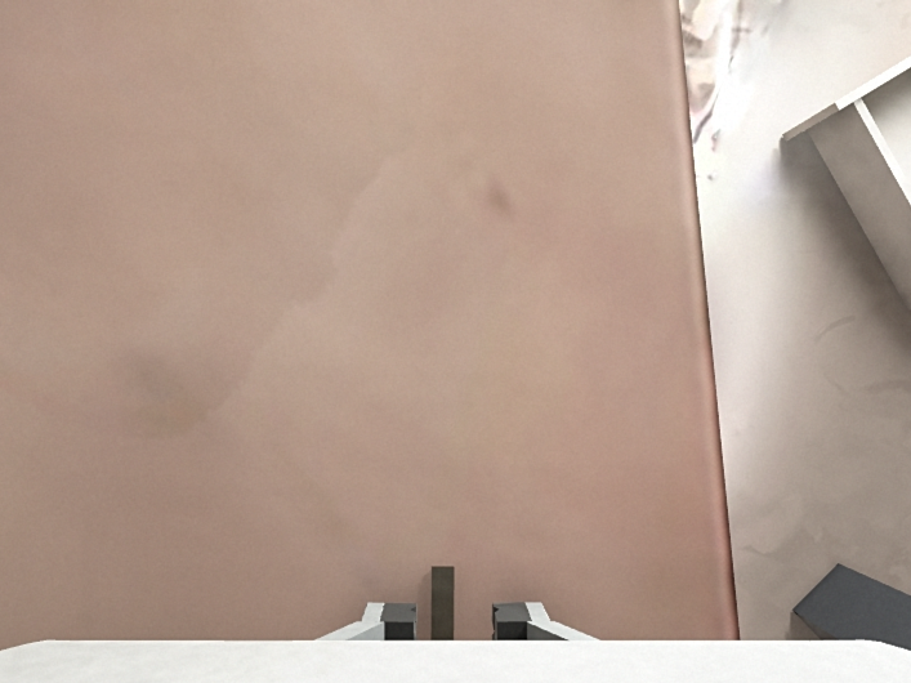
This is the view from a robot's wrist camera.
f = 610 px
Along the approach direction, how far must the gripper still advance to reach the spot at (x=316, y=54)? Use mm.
6 mm

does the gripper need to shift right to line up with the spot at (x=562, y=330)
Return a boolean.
true

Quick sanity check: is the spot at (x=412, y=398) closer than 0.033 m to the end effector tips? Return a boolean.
false

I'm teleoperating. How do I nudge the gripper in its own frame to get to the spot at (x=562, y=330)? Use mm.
34 mm right / 89 mm up / 7 mm forward

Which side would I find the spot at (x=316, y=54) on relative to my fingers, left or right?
left

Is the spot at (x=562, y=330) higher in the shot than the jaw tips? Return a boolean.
true

